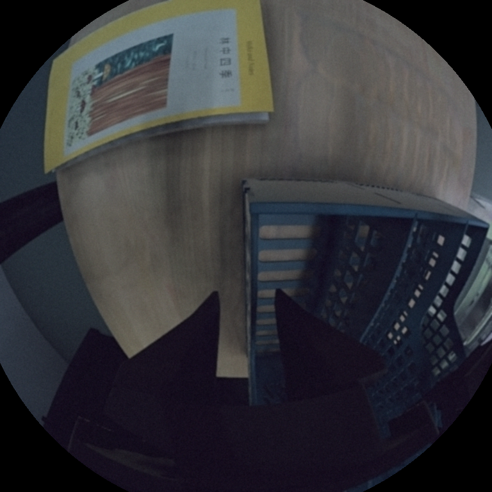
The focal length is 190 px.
Question: How much further along its pointing direction must the tool tip go to reach the level of the spot at pixel (264, 266), in cm? Answer in JSON.
Answer: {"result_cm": 6.4}

Question: Quick check: fingertips to the spot at pixel (276, 266), along the approach axis, how far, in cm? Answer in JSON.
Answer: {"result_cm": 6.4}

Question: Tell me whether the spot at pixel (276, 266) is left or right of the end effector. Answer in JSON.
Answer: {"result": "right"}

Question: Verify: TCP axis passes within 1.1 centimetres of the spot at pixel (264, 266). Answer in JSON.
Answer: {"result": false}

Question: How far are you from the spot at pixel (259, 259)? Measure from the fingertips. Give it in cm. Answer in JSON.
Answer: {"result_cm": 7.0}

